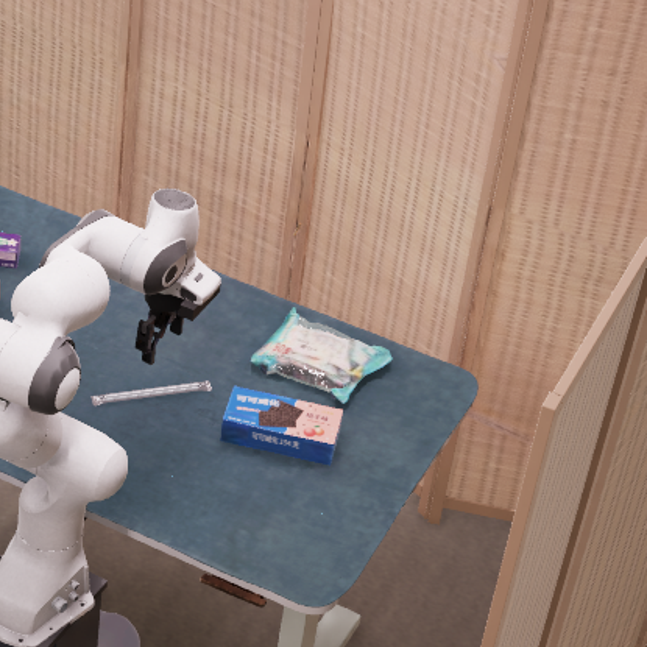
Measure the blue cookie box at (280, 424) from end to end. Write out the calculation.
Physical span ≈ 21.3 cm
Edge pixels: (224, 412), (338, 438)
Span in the image = √((338 - 224)² + (438 - 412)²) = 117 px
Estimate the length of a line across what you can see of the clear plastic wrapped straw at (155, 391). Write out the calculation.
Physical span ≈ 22.9 cm
Edge pixels: (92, 400), (210, 385)
Span in the image = √((210 - 92)² + (400 - 385)²) = 119 px
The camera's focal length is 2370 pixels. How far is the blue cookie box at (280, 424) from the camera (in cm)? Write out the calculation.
Depth = focal length × physical span / span in the image = 2370 × 21.3 / 117 = 431.5 cm
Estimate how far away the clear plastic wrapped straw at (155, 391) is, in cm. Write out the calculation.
Depth = focal length × physical span / span in the image = 2370 × 22.9 / 119 = 456.1 cm
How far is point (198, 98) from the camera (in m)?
5.219
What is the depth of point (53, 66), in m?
5.490
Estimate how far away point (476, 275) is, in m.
4.836
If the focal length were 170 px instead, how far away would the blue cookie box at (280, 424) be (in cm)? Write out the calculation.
Depth = focal length × physical span / span in the image = 170 × 21.3 / 117 = 30.9 cm
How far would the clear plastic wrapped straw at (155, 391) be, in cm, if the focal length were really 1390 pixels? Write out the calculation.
Depth = focal length × physical span / span in the image = 1390 × 22.9 / 119 = 267.5 cm
